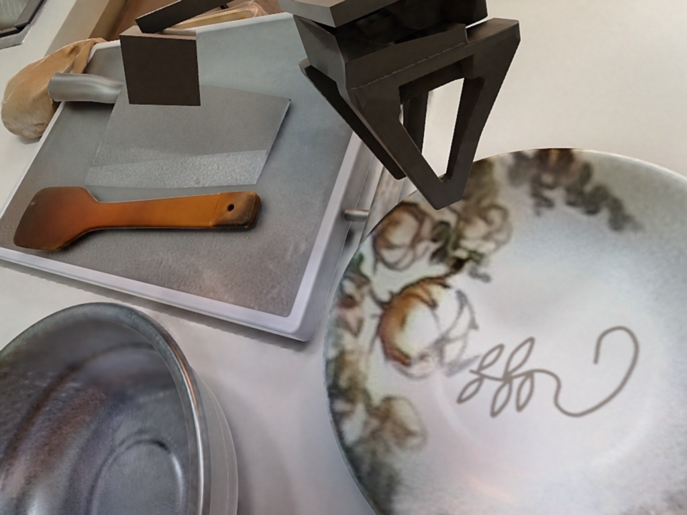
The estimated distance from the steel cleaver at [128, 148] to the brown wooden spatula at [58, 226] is 0.09 meters.
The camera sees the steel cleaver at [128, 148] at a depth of 0.41 meters.
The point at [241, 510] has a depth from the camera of 0.26 meters.
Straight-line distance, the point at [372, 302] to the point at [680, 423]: 0.14 meters.
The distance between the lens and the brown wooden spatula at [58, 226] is 0.40 meters.
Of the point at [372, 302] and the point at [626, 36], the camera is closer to the point at [372, 302].
